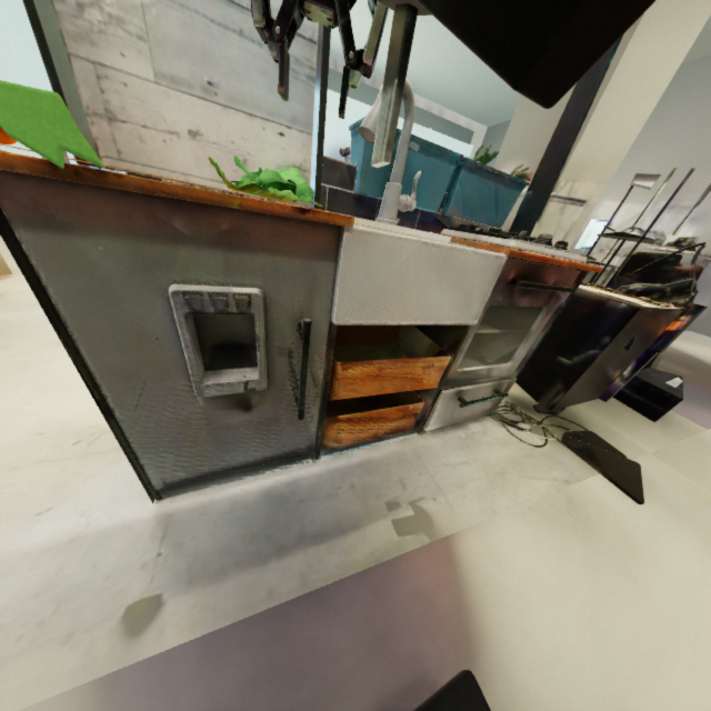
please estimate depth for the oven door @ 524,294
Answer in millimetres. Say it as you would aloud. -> five hundred sixty-five millimetres
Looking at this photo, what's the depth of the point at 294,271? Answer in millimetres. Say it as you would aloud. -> three hundred twenty-seven millimetres
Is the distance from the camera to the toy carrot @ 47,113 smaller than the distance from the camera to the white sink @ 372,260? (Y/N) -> Y
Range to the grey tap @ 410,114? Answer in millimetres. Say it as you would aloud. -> four hundred twenty-five millimetres
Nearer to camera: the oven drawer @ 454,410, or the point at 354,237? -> the point at 354,237
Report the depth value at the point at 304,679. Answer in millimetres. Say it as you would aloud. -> three hundred twenty-two millimetres
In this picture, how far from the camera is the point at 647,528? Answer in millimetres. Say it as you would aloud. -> six hundred one millimetres
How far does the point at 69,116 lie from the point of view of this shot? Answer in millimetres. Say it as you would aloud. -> one hundred seventy-seven millimetres
